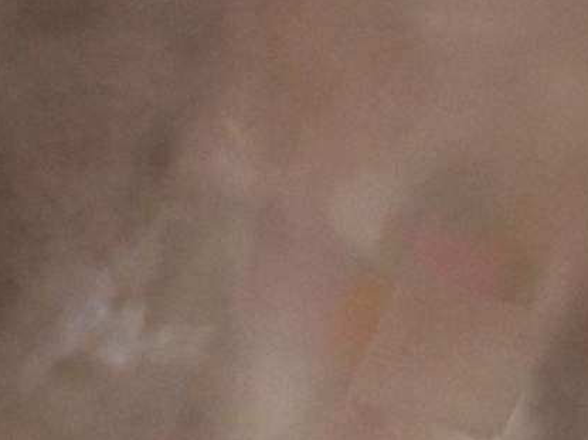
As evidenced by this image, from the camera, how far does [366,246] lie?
200 mm

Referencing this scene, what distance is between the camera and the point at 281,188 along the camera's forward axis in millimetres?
199

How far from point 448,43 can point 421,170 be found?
0.077 ft

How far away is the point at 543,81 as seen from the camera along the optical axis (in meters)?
0.197

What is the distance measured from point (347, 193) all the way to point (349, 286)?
17 mm

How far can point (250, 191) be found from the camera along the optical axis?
20.0 centimetres

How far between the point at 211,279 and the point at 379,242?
3.2 cm

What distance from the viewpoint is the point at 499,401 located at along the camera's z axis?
201mm

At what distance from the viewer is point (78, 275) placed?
201 mm

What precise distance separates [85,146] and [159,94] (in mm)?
16

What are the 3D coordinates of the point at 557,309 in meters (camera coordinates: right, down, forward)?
(0.049, 0.017, 0.200)

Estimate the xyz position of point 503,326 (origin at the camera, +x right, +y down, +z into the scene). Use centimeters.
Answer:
(3.9, 2.0, 20.0)

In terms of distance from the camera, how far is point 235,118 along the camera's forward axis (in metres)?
0.199

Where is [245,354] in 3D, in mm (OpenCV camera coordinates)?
(-9, 25, 202)

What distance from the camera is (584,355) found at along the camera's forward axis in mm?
200

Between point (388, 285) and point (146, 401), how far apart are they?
5.0 cm

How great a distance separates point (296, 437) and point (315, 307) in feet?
0.082

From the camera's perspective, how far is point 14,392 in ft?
0.667
